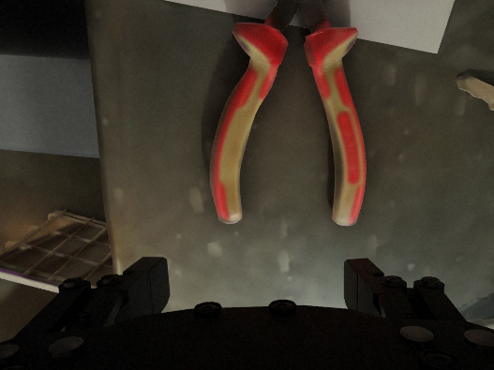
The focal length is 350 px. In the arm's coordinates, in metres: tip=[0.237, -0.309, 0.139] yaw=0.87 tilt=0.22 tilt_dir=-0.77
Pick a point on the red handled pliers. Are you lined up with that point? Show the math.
Red handled pliers: pixel (266, 39)
Where the gripper would land: (261, 215)
Error right in the image ≈ 0.003 m
Error up in the image ≈ 0.081 m
Image right, in the arm's axes = (cos(yaw), sin(yaw)) = (cos(0.87), sin(0.87)) = (0.645, 0.764)
Image up, in the arm's axes = (-sin(yaw), cos(yaw)) = (-0.764, 0.645)
Move = error right × image right + error up × image up = 0.003 × (0.645, 0.764) + 0.081 × (-0.764, 0.645) = (-0.060, 0.055) m
New position = tip + move = (0.237, -0.309) + (-0.060, 0.055) = (0.177, -0.254) m
Distance to move = √((-0.060)² + 0.055²) = 0.081 m
Lined up (within 0.02 m)? 0.081 ≥ 0.02, so no
